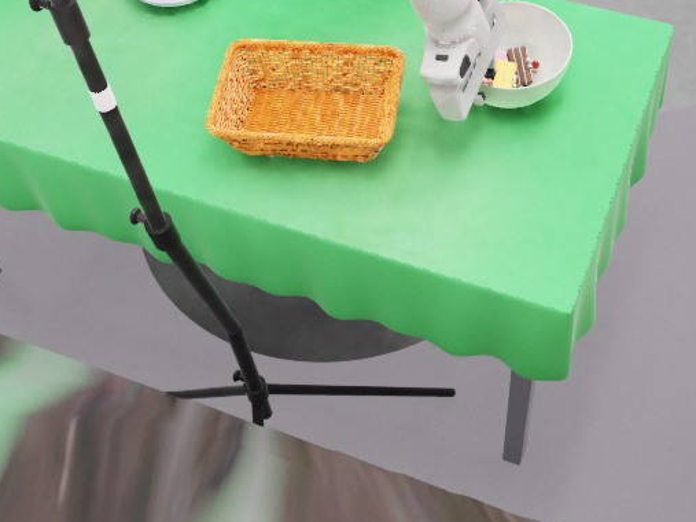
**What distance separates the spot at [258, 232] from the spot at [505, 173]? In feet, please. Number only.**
1.3

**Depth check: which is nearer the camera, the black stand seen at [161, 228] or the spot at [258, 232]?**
black stand seen at [161, 228]

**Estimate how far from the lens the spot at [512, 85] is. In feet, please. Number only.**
5.5

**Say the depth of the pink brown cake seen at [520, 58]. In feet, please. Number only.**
5.6

